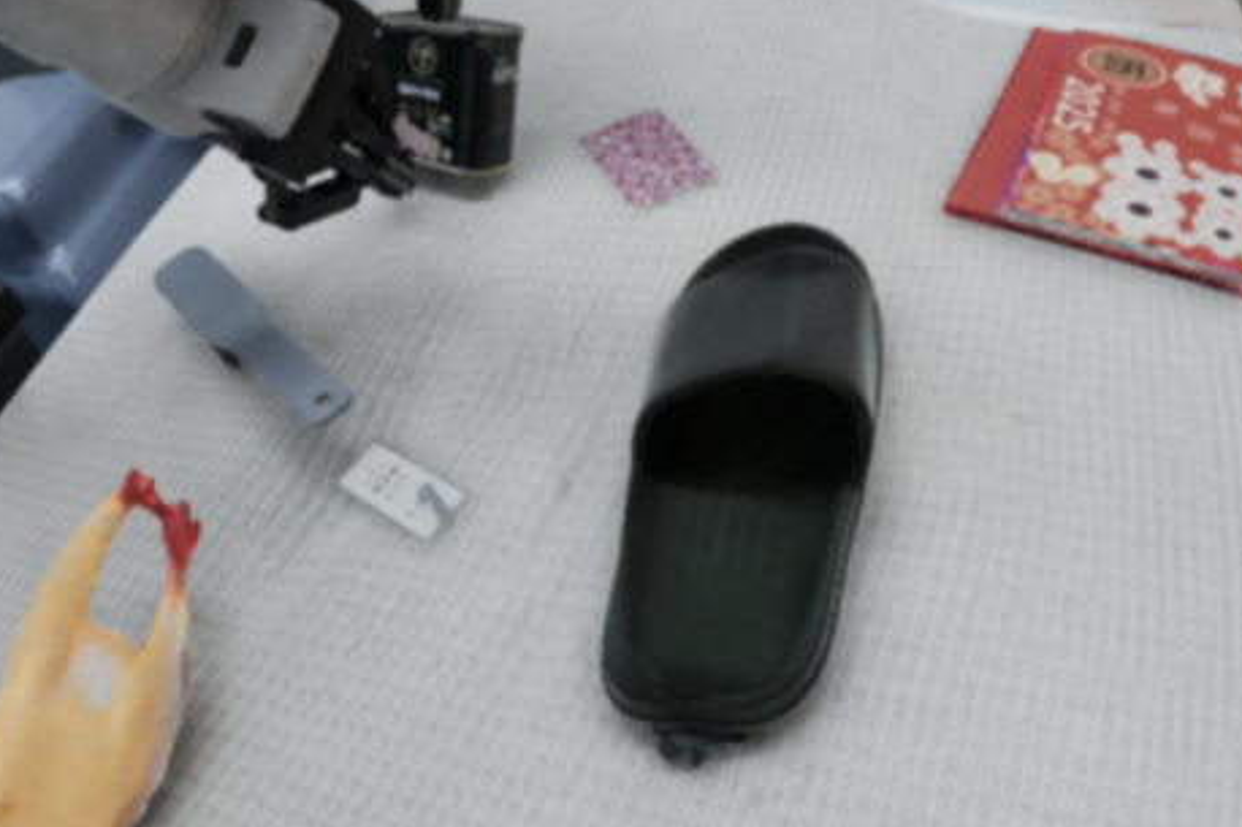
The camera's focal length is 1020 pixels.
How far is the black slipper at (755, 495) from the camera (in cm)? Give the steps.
Actual span: about 9.8 cm
Endpoints: (632, 471), (859, 516)
Apparent span = sqrt((859 - 632)^2 + (516 - 471)^2) = 231 px
Distance = focal length * actual span / apparent span = 1020 * 9.8 / 231 = 43.3 cm
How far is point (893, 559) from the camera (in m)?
0.409
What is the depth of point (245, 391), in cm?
56.2
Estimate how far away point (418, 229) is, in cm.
63.1
